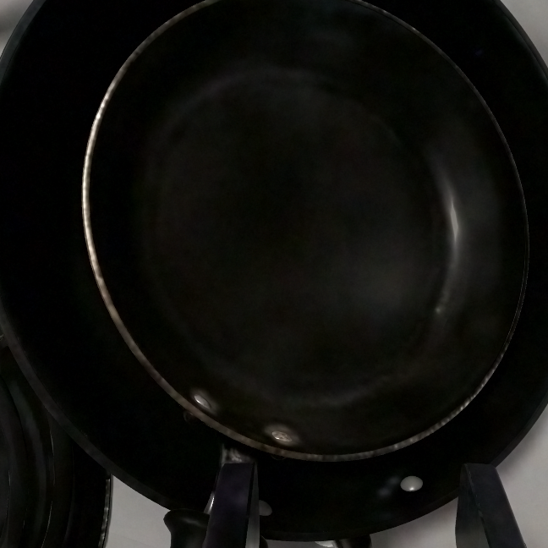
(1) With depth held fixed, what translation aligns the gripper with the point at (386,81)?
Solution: 2.5 centimeters to the right, 5.6 centimeters up
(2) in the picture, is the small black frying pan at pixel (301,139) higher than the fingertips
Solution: yes
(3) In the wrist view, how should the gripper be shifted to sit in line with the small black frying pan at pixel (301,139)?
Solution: 1.7 centimeters to the left, 3.2 centimeters up
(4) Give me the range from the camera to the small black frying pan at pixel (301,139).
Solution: ~31.8 centimeters
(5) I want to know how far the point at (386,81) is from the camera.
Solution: ~33.4 centimeters
